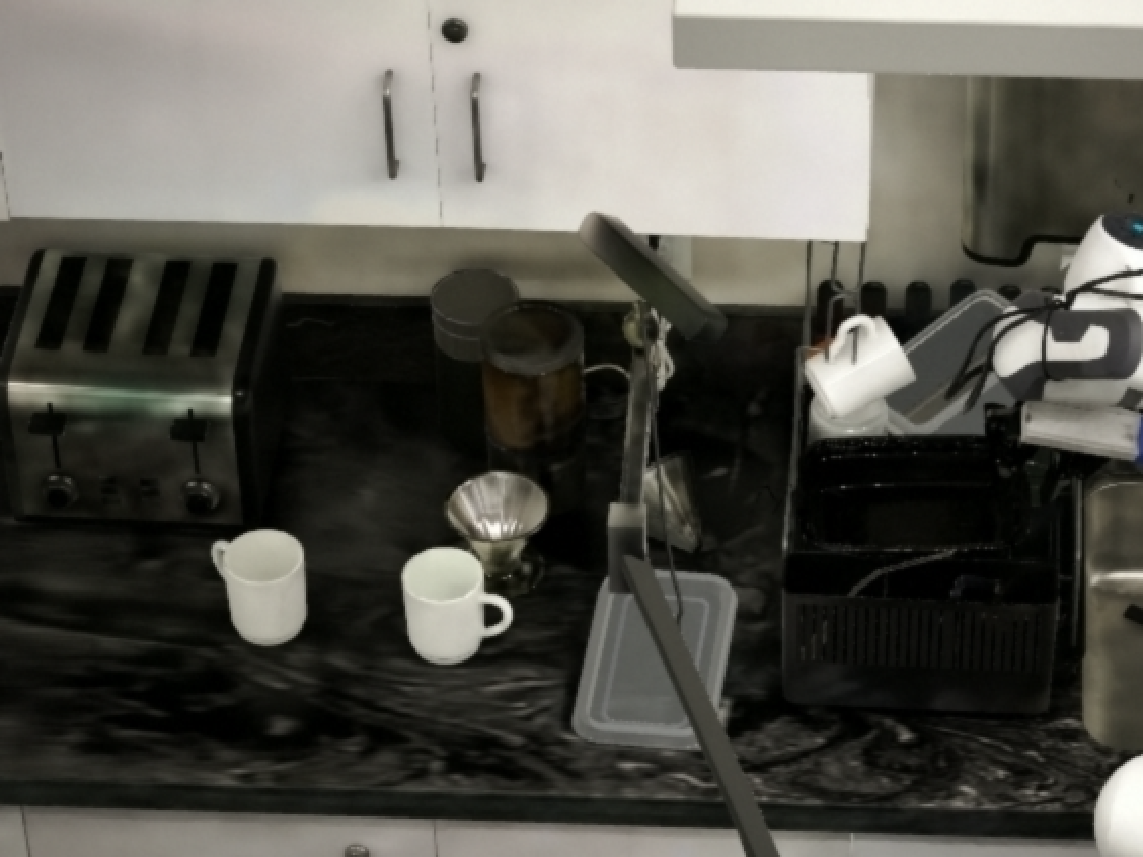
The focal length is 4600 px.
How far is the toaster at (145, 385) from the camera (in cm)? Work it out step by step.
Physical size: about 27.8 cm
Edge pixels: (139, 526), (151, 253)
Apparent size = sqrt((151 - 139)^2 + (526 - 253)^2) = 273 px
Depth = focal length * physical size / apparent size = 4600 * 27.8 / 273 = 468.4 cm
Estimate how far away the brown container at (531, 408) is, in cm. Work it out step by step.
Physical size: about 10.1 cm
Edge pixels: (484, 410), (585, 406)
Apparent size = sqrt((585 - 484)^2 + (410 - 406)^2) = 101 px
Depth = focal length * physical size / apparent size = 4600 * 10.1 / 101 = 460.0 cm
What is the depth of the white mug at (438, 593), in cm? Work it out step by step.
Physical size: about 11.1 cm
Edge pixels: (412, 557), (478, 649)
Apparent size = sqrt((478 - 412)^2 + (649 - 557)^2) = 113 px
Depth = focal length * physical size / apparent size = 4600 * 11.1 / 113 = 451.9 cm
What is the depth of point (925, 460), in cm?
448.0
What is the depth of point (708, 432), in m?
4.748
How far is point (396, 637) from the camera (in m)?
4.521
